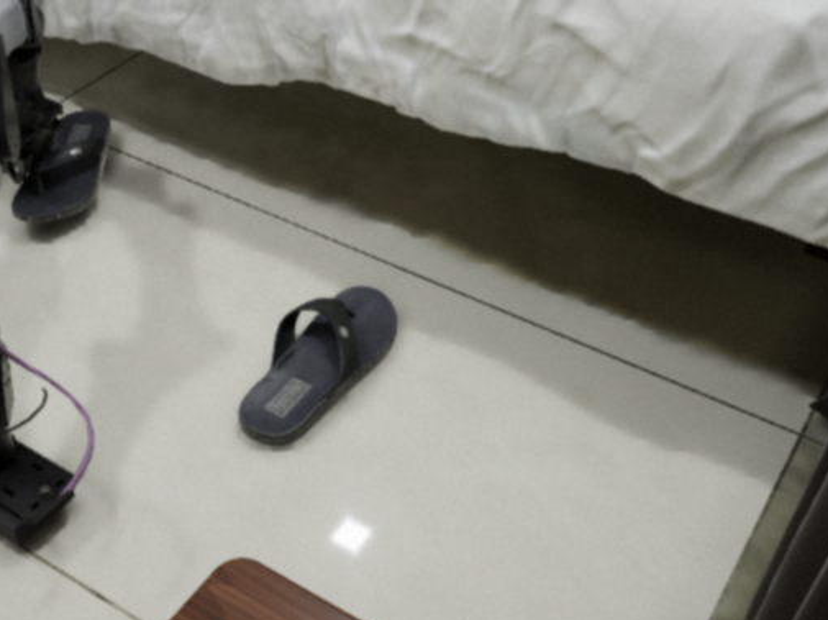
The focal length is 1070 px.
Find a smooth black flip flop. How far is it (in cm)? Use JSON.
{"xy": [323, 371], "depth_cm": 125.5}
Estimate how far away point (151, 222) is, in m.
1.485
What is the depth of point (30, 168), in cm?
146.0
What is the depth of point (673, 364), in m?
1.294
